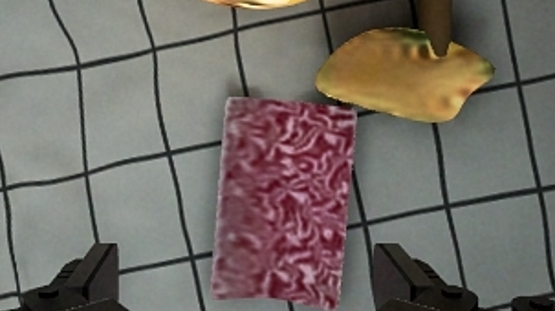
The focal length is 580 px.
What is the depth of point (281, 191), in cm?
25.3
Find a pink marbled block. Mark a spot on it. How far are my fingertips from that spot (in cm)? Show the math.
Where the fingertips would meet: at (245, 268), depth ≈ 18.9 cm
Pink marbled block: at (299, 264), depth ≈ 25.1 cm
Ahead = object depth − fingertip depth = 25.1 − 18.9 = 6.2 cm
Right of the fingertips ≈ 2.5 cm
Down from the fingertips ≈ 1.9 cm
Distance = √(ahead² + right² + down²) = √(6.2² + 2.5² + 1.9²) = 6.9 cm
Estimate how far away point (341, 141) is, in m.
0.24
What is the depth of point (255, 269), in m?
0.25
